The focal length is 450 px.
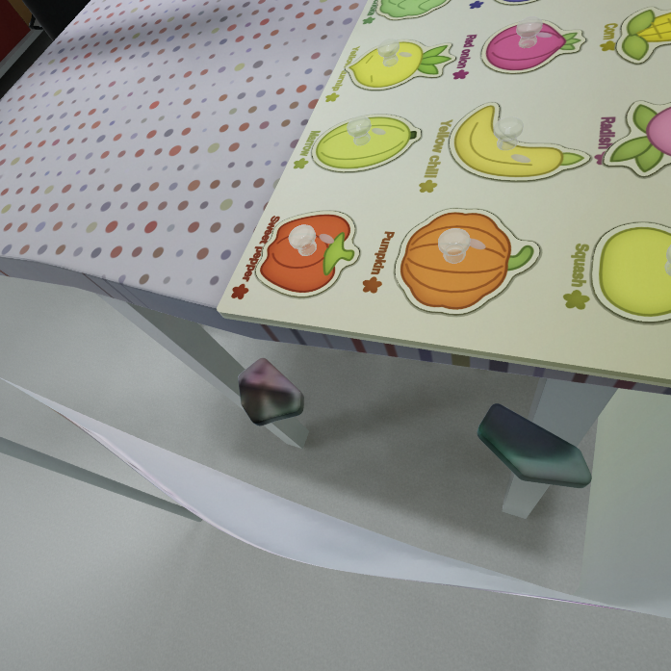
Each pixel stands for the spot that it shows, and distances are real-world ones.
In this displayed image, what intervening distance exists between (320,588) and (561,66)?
0.85 meters

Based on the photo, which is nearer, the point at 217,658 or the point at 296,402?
the point at 296,402

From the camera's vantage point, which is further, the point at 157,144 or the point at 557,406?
the point at 557,406

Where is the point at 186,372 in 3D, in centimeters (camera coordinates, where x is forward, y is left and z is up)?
(113.3, 37.8, -9.3)

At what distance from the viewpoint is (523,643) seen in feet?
2.34

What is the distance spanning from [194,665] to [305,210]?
0.91m

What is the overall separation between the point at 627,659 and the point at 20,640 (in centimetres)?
110.5

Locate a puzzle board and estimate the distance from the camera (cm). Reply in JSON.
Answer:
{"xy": [410, 188], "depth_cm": 21.2}

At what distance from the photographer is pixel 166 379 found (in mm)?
1138

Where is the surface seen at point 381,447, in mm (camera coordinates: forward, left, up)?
(915, -93, -226)

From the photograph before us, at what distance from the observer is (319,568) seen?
83.8 centimetres

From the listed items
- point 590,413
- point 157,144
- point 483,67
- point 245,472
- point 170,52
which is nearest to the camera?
point 483,67

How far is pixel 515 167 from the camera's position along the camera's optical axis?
0.20 meters

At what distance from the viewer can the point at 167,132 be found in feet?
1.00

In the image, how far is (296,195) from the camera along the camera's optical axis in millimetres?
231

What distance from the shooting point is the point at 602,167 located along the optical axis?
7.47 inches

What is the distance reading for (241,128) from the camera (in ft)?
0.94

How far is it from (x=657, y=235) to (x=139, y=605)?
1050 mm
